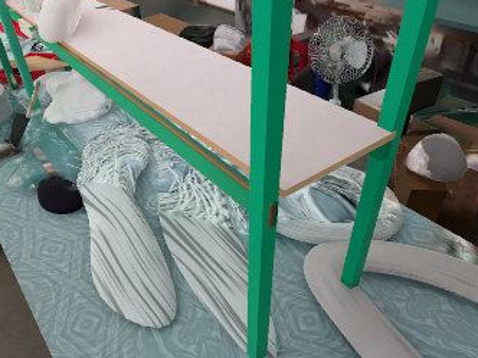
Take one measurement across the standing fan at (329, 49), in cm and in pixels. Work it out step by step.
True size ≈ 35.7 cm
Edges: (311, 35), (362, 74)
Size in pixels = √((362 - 311)² + (74 - 35)²) = 64 px
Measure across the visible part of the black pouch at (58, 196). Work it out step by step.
True size ≈ 18.0 cm
Edges: (37, 196), (82, 196)
Size in pixels = 82 - 37 = 45 px
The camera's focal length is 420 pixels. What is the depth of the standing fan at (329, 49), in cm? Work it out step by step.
Distance = focal length × true size / size in pixels = 420 × 35.7 / 64 = 234.3 cm
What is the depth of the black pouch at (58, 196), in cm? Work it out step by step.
Distance = focal length × true size / size in pixels = 420 × 18.0 / 45 = 168.0 cm
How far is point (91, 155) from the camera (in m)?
1.75
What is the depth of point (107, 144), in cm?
182.0
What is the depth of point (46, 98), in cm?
231.1
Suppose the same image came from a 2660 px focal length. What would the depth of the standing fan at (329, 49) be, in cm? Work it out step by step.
Distance = focal length × true size / size in pixels = 2660 × 35.7 / 64 = 1483.8 cm
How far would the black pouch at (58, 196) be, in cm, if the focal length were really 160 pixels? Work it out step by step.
Distance = focal length × true size / size in pixels = 160 × 18.0 / 45 = 64.0 cm
